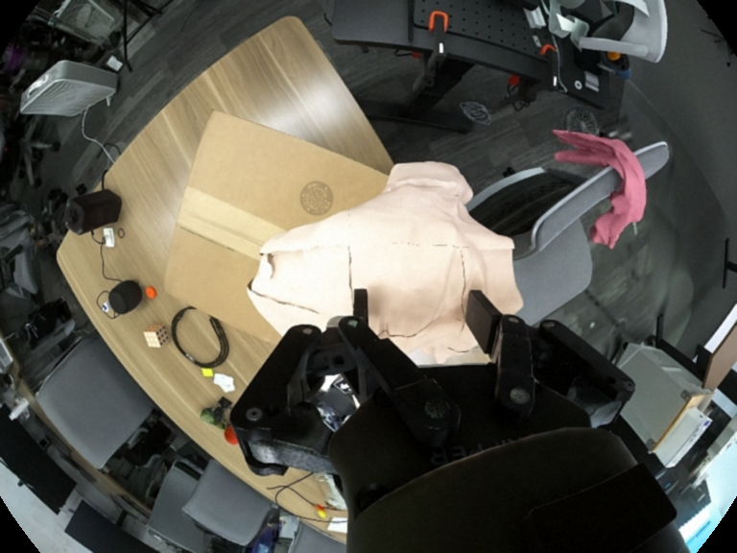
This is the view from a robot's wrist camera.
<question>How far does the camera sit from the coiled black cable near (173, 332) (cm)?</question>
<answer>79.3 cm.</answer>
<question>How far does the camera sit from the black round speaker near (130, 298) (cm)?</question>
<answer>68.4 cm.</answer>
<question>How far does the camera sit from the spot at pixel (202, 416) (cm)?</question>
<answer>90.0 cm.</answer>
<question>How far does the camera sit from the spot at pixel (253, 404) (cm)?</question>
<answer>7.6 cm.</answer>
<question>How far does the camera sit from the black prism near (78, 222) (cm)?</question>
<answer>51.2 cm.</answer>
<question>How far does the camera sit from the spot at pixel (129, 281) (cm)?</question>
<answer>70.6 cm.</answer>
